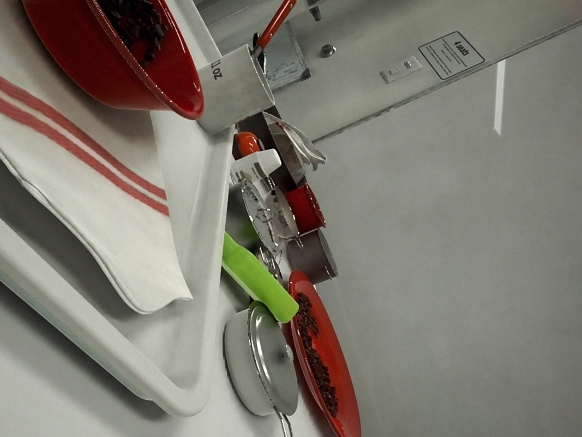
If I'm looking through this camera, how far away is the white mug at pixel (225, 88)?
0.475 meters
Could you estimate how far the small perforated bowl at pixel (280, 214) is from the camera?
0.597 meters
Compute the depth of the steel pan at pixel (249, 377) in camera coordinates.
0.312 meters
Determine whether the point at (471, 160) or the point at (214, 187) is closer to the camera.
The point at (214, 187)
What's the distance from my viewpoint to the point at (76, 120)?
0.235 meters
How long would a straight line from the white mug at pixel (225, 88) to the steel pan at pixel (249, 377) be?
0.328 meters
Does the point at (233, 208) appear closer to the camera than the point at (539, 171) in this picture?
Yes
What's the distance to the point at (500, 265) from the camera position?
0.851 meters
